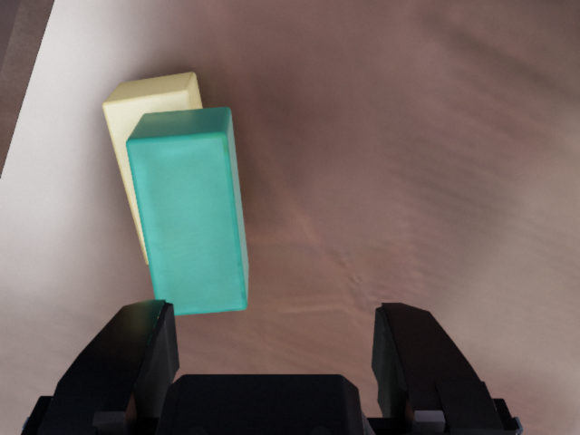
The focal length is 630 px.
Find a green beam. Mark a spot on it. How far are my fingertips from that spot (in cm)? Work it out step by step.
Where the fingertips would meet: at (274, 325), depth: about 16.5 cm
Green beam: at (209, 215), depth: about 19.0 cm
Ahead = object depth - fingertip depth = 19.0 - 16.5 = 2.5 cm
Right of the fingertips: about -2.0 cm
Down from the fingertips: about -2.9 cm
Total distance = sqrt(ahead^2 + right^2 + down^2) = sqrt(2.5^2 + (-2.0)^2 + (-2.9)^2) = 4.3 cm
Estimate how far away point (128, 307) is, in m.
0.154
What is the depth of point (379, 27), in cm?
22.5
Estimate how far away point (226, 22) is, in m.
0.222
